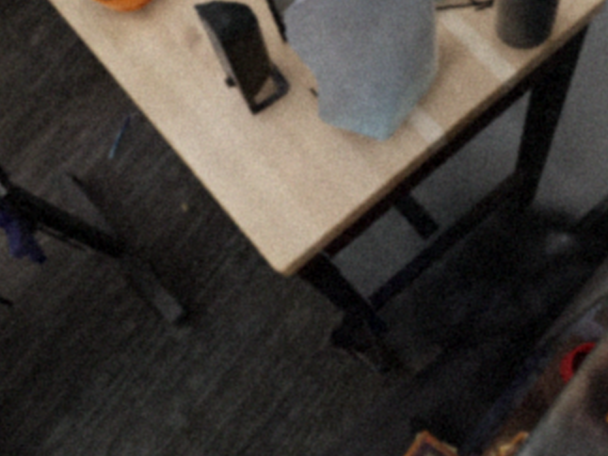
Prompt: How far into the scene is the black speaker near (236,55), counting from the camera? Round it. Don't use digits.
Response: Eighty-two centimetres.

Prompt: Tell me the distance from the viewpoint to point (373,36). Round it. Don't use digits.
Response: Seventy-three centimetres.

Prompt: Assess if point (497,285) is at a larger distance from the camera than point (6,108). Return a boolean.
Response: False

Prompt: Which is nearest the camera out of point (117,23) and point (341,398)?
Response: Point (117,23).

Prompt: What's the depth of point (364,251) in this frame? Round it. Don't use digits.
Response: One hundred eighty-seven centimetres.

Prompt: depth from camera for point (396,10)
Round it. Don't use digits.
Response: Seventy-two centimetres.

